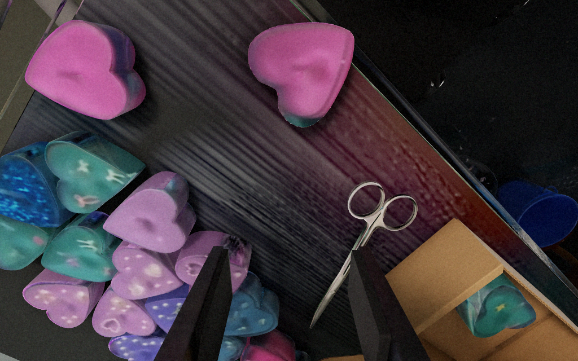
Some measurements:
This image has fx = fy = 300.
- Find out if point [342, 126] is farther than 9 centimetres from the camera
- yes
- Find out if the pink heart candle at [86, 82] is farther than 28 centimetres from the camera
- no
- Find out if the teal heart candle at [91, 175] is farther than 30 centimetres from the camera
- no
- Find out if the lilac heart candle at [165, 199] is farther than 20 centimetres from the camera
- no
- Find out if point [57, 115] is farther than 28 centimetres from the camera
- no
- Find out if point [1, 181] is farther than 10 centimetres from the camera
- yes
